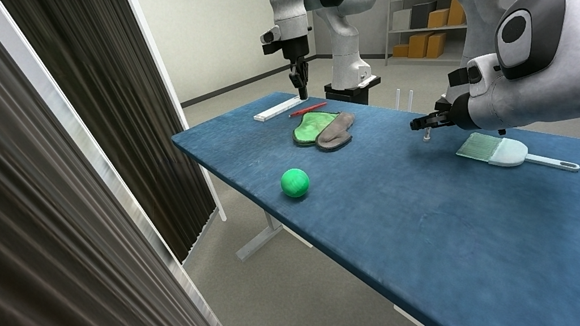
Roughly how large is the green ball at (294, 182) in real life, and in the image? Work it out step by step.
Actual size ≈ 6.1 cm
Edge pixels: (280, 182), (309, 182)
Size in pixels = 309 - 280 = 29 px
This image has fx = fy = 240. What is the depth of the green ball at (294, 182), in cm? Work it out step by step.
Depth = focal length * actual size / size in pixels = 240 * 6.1 / 29 = 50.5 cm
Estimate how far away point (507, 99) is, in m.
0.355
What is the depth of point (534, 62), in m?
0.305
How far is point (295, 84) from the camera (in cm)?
68.5
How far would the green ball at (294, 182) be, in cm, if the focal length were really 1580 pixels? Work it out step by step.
Depth = focal length * actual size / size in pixels = 1580 * 6.1 / 29 = 332.3 cm
